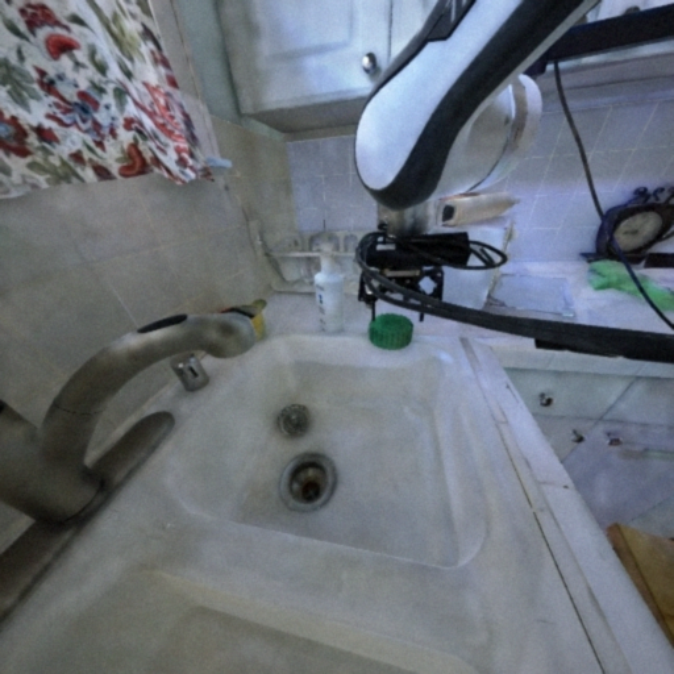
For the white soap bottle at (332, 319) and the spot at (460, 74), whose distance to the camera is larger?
Looks like the white soap bottle at (332, 319).
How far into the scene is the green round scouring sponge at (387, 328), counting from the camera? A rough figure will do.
About 19 inches from the camera.
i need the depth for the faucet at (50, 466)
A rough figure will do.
Roughly 9 inches from the viewpoint.
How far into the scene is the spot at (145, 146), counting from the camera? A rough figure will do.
I'd estimate 11 inches.
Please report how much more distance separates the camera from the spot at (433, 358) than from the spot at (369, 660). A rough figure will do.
By about 9 inches.
